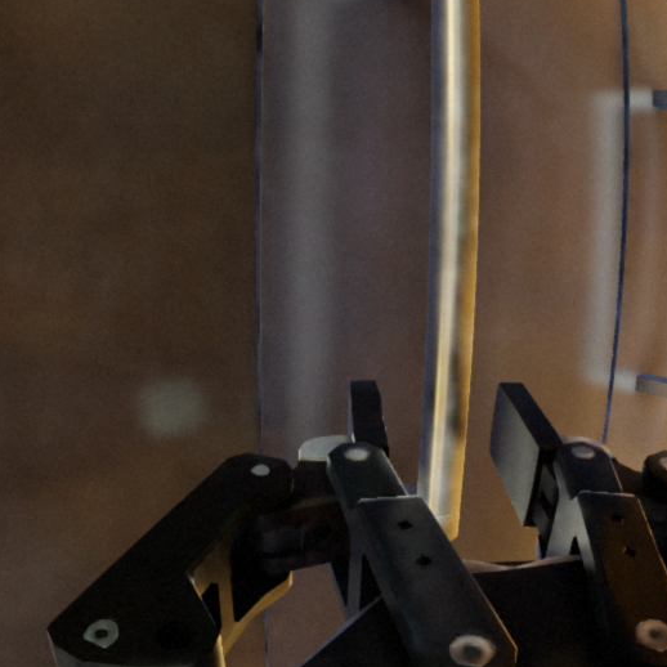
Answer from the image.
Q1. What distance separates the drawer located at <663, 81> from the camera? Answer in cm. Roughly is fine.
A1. 33 cm.

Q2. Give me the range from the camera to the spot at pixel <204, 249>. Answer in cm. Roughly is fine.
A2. 15 cm.

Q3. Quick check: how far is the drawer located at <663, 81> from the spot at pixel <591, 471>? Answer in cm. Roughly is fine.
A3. 31 cm.

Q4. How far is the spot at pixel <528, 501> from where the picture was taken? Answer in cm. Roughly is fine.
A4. 14 cm.

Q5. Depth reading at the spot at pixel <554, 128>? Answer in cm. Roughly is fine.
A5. 25 cm.

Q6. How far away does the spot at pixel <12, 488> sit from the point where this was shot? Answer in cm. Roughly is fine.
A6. 13 cm.

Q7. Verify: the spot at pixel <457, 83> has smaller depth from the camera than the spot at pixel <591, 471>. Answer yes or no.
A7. No.

